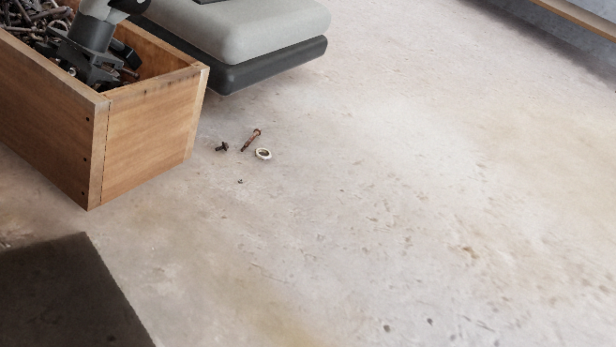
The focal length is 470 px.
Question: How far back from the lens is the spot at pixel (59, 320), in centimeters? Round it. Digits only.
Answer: 58

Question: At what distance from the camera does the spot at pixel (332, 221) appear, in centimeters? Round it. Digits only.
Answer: 91

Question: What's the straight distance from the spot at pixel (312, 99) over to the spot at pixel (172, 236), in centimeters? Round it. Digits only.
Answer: 67

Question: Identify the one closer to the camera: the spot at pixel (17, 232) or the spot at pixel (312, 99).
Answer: spot at pixel (17, 232)

